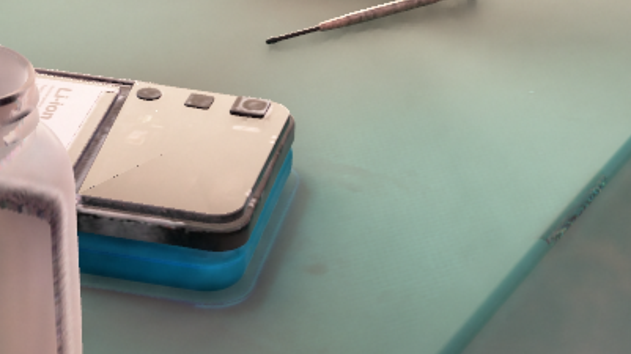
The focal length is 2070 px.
Question: The spot at pixel x=178, y=274 vs the spot at pixel x=375, y=18, which is nearer the lens?
A) the spot at pixel x=178, y=274
B) the spot at pixel x=375, y=18
Answer: A) the spot at pixel x=178, y=274

Question: Let me know the depth of the spot at pixel x=11, y=277.
A) 8 inches
B) 16 inches
C) 4 inches
Answer: B) 16 inches

Question: Please estimate how far the spot at pixel x=158, y=213 lies from the spot at pixel x=68, y=136.
A) 2 inches
B) 1 inch
Answer: A) 2 inches

Question: Now find how far the spot at pixel x=178, y=274 is from the spot at pixel x=11, y=186.
A) 3 inches
B) 6 inches
C) 9 inches
D) 4 inches
Answer: B) 6 inches

Question: Give me the range from the camera to the spot at pixel x=68, y=136.
A) 12 inches
B) 22 inches
Answer: B) 22 inches

